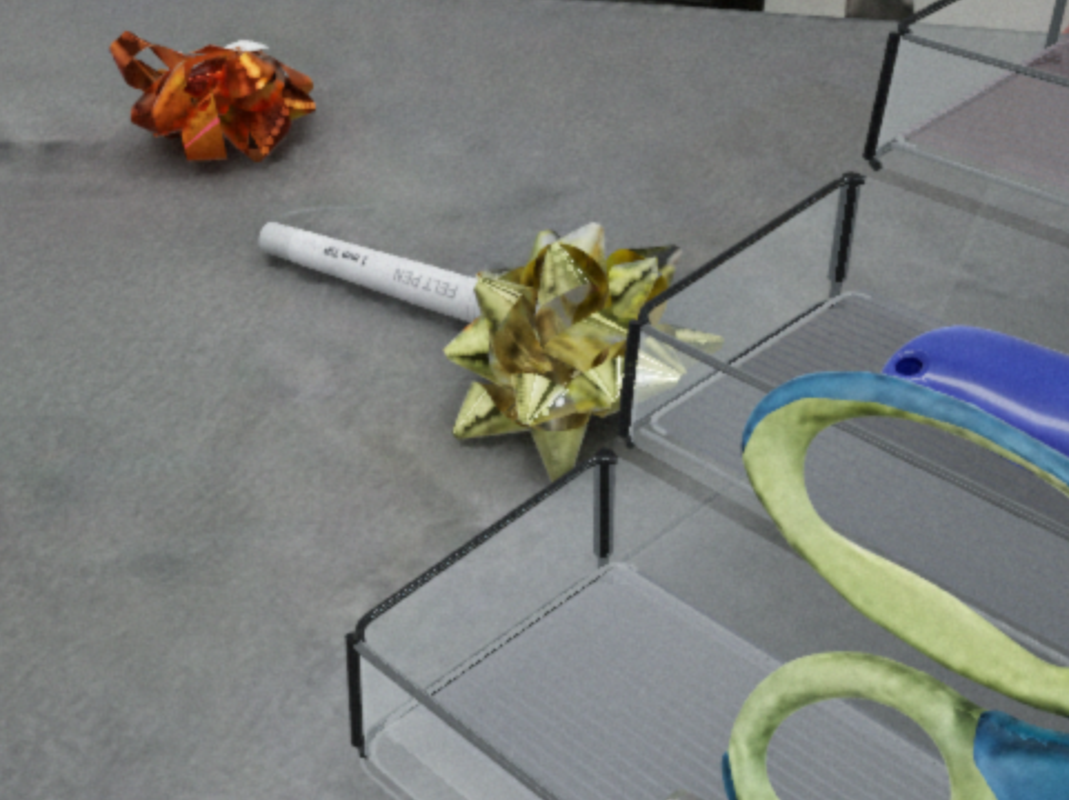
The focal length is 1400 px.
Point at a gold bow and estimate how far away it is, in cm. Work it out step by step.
Position in the image: (554, 327)
Edge pixels: (509, 432), (596, 224)
Span in pixels = √((596 - 509)² + (432 - 224)²) = 225 px
Real span ≈ 5.5 cm
Distance = focal length × real span / span in pixels = 1400 × 5.5 / 225 = 34.2 cm
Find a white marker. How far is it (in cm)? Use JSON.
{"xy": [363, 261], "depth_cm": 41.1}
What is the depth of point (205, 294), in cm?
42.4
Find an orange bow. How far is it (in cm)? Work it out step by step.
Position in the image: (212, 112)
Edge pixels: (142, 94), (315, 107)
Span in pixels = √((315 - 142)² + (107 - 94)²) = 173 px
Real span ≈ 6.0 cm
Distance = focal length × real span / span in pixels = 1400 × 6.0 / 173 = 48.6 cm
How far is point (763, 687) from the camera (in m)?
0.24
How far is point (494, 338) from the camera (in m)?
0.35
